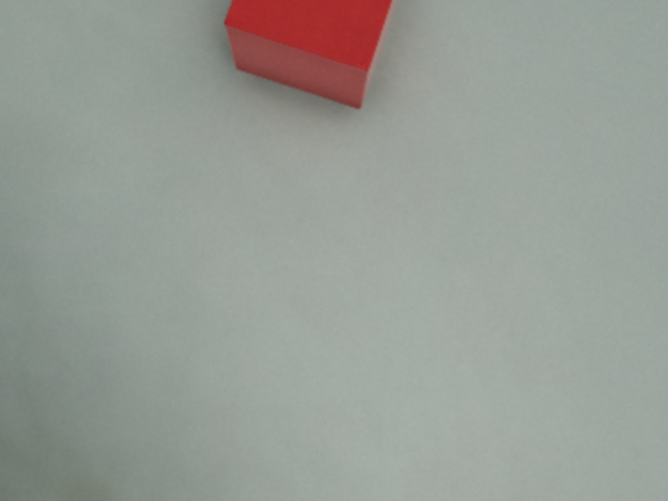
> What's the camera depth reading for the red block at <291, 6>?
approximately 25.1 cm
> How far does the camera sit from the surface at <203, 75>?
approximately 28.9 cm
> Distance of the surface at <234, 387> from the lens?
approximately 27.9 cm
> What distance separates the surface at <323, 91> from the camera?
approximately 28.2 cm
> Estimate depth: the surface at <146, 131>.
approximately 28.7 cm
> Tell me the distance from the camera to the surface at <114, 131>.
approximately 28.7 cm
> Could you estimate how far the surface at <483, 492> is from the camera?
approximately 27.7 cm
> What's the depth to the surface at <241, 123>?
approximately 28.8 cm
